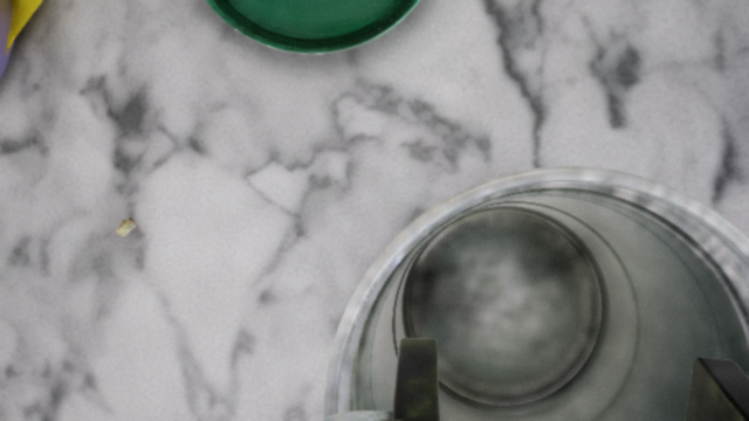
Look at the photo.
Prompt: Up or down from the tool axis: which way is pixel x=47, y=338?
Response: down

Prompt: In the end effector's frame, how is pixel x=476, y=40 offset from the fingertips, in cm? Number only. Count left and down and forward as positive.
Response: [0.7, -5.9, 13.5]

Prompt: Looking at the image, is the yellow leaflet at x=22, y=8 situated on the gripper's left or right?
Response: left

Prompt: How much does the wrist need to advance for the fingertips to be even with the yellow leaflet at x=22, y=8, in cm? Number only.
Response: 12.8

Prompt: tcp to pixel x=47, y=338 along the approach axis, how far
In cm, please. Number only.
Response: 11.6

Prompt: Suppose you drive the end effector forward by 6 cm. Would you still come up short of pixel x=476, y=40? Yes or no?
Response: Yes.

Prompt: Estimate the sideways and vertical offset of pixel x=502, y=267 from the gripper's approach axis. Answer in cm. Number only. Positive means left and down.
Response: [-0.2, 1.3]

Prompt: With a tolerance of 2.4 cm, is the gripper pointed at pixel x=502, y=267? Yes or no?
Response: Yes.

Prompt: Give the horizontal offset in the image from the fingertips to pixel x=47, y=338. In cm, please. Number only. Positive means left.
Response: 15.2

